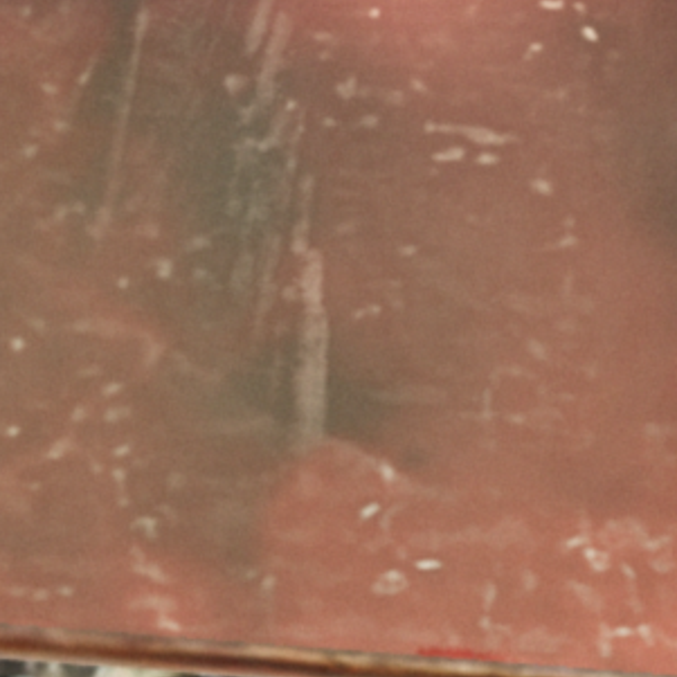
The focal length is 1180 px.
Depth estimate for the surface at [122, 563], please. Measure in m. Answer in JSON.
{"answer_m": 0.177}
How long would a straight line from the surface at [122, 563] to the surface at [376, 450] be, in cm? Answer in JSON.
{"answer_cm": 4.1}
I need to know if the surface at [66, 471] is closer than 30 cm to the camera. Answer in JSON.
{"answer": true}
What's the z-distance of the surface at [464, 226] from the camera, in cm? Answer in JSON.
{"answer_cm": 18.7}
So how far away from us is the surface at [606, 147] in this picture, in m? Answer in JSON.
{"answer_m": 0.189}
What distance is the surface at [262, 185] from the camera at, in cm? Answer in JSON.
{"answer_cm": 19.2}
